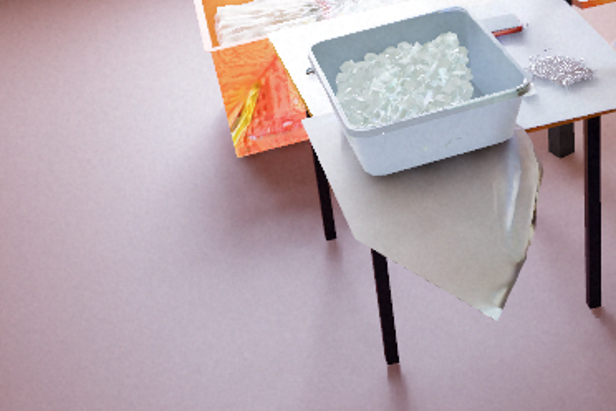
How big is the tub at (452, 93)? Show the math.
Real size ≈ 30.7 cm
Edges: (334, 112), (516, 61)
Apparent size = sqrt((516 - 334)^2 + (112 - 61)^2) = 189 px
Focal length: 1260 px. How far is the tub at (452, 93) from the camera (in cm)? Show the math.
Distance from the camera = focal length * real size / apparent size = 1260 * 30.7 / 189 = 204.7 cm
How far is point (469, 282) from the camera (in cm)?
177.1
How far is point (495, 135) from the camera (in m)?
2.032
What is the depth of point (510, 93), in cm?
192.4
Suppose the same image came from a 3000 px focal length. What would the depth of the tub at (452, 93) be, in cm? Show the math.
Distance from the camera = focal length * real size / apparent size = 3000 * 30.7 / 189 = 487.3 cm
